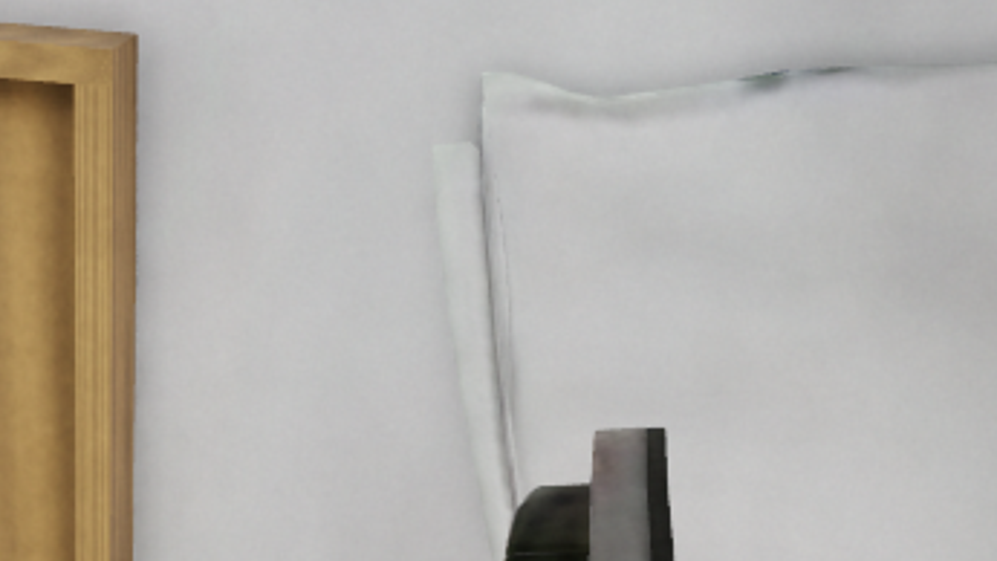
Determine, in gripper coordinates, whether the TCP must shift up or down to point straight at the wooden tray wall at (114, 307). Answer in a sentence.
Move the gripper down.
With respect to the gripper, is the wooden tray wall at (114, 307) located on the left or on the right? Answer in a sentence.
The answer is left.
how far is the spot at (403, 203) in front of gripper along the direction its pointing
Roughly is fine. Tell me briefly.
Around 25 cm to go.
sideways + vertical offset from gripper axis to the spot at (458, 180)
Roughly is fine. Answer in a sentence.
It's 7 cm left and 4 cm down.
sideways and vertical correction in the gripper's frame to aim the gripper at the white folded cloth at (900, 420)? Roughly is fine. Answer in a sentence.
It's 4 cm right and 10 cm down.
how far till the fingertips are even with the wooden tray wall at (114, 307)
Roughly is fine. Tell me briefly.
Something like 23 cm.
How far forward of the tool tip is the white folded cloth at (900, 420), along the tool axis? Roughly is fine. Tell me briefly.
Approx. 24 cm.
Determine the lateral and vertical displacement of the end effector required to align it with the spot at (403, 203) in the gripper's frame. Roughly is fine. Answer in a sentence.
It's 8 cm left and 5 cm down.
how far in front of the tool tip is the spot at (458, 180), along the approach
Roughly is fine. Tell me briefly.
Roughly 25 cm ahead of the tips.
